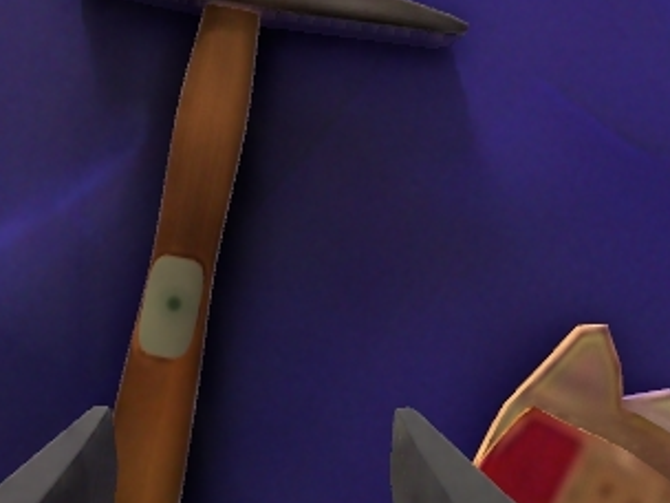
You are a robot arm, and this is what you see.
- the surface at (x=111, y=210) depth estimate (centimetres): 21
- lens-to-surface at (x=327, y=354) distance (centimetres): 22
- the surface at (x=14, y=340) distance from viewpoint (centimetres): 21
